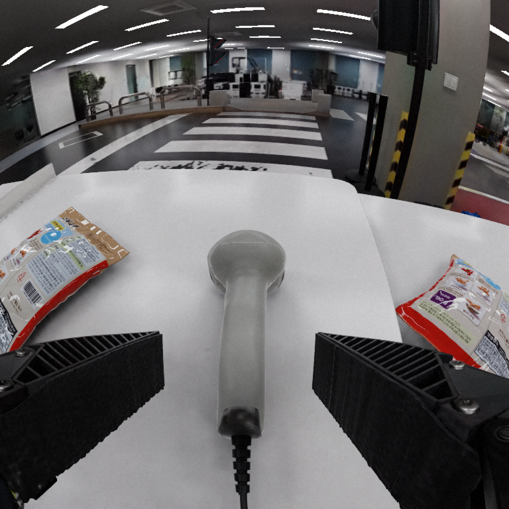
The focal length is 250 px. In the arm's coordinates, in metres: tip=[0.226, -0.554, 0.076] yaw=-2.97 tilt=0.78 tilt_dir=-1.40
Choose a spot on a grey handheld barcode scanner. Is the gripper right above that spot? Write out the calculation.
Grey handheld barcode scanner: pixel (240, 370)
Going straight down, the gripper lands at: (241, 385)
Gap right in the image ~ 0.000 m
Gap up in the image ~ 0.008 m
Image right, in the arm's axes = (cos(yaw), sin(yaw)) = (cos(-2.97), sin(-2.97)) = (-0.985, -0.171)
Image up, in the arm's axes = (-sin(yaw), cos(yaw)) = (0.171, -0.985)
Move = gap right * image right + gap up * image up = 0.000 * (-0.985, -0.171) + 0.008 * (0.171, -0.985) = (0.001, -0.008) m
Target = tip + move = (0.226, -0.554) + (0.001, -0.008) = (0.227, -0.562) m
Distance to move = sqrt(0.001**2 + (-0.008)**2) = 0.008 m
Lined up (within 0.02 m)? 0.008 < 0.02, so yes
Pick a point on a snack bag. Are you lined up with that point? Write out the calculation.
Snack bag: pixel (69, 245)
Going straight down, the gripper lands at: (241, 385)
Gap right in the image ~ -0.203 m
Gap up in the image ~ 0.138 m
Image right, in the arm's axes = (cos(yaw), sin(yaw)) = (cos(-2.97), sin(-2.97)) = (-0.985, -0.171)
Image up, in the arm's axes = (-sin(yaw), cos(yaw)) = (0.171, -0.985)
Move = gap right * image right + gap up * image up = -0.203 * (-0.985, -0.171) + 0.138 * (0.171, -0.985) = (0.224, -0.101) m
Target = tip + move = (0.226, -0.554) + (0.224, -0.101) = (0.450, -0.655) m
Distance to move = sqrt(0.224**2 + (-0.101)**2) = 0.246 m
Lined up (within 0.02 m)? 0.246 >= 0.02, so no
